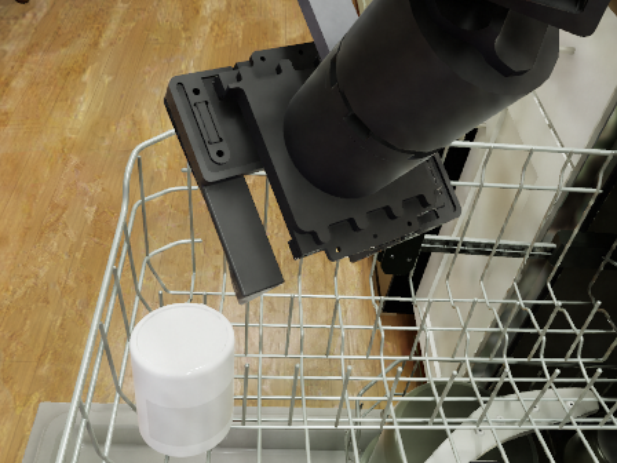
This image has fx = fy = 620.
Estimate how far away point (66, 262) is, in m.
1.41
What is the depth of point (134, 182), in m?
1.63
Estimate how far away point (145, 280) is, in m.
1.40
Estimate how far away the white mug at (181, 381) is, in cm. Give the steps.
True span ~ 12.2 cm
Endpoints: (181, 303), (181, 457)
Apparent span = 457 - 303 = 154 px
Depth = focal length * true span / apparent span = 620 * 12.2 / 154 = 49.1 cm
